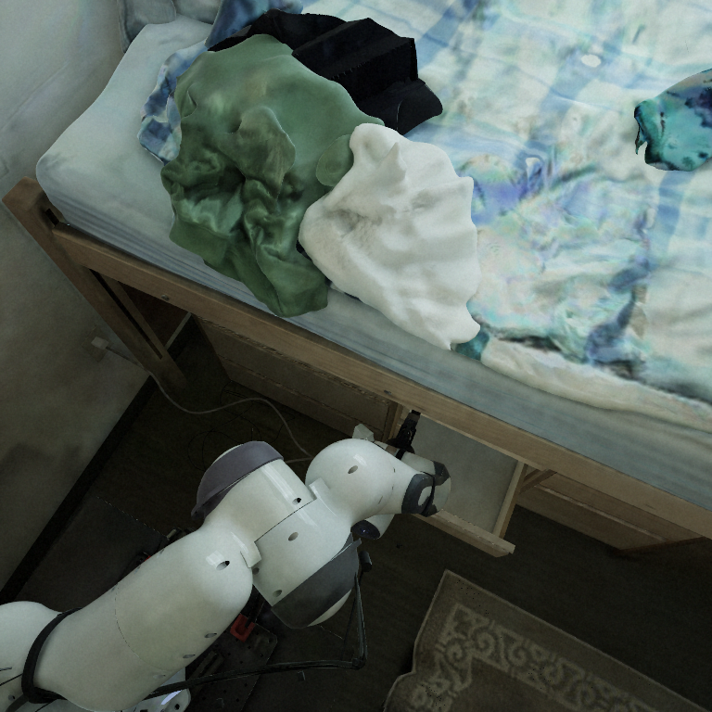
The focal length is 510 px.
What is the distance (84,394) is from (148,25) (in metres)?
1.002

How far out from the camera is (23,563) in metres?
1.546

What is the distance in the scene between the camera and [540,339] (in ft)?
2.507

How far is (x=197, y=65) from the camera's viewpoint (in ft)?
2.788

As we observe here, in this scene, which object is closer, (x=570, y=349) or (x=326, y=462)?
(x=326, y=462)

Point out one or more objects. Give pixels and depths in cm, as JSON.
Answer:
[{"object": "green cloth", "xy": [265, 159], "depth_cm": 79.0}, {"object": "teal cloth", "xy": [670, 111], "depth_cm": 93.5}, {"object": "white towel", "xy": [400, 236], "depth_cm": 76.0}]

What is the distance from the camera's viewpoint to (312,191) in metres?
0.842

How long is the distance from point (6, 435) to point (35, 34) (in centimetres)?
91.9

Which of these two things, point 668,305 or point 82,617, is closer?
point 82,617

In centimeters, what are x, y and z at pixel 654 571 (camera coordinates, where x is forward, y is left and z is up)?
(165.9, -97.8, -70.5)

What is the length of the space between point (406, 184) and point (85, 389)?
1211 mm

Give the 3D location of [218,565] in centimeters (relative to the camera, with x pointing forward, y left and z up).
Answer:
(49.1, 13.3, -20.3)

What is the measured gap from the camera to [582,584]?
163.5 cm

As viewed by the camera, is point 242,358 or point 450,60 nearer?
point 450,60

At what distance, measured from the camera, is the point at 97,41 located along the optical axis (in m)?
1.101

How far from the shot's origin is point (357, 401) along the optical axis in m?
1.451

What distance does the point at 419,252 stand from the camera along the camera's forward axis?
0.755m

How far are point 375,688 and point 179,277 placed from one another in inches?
51.28
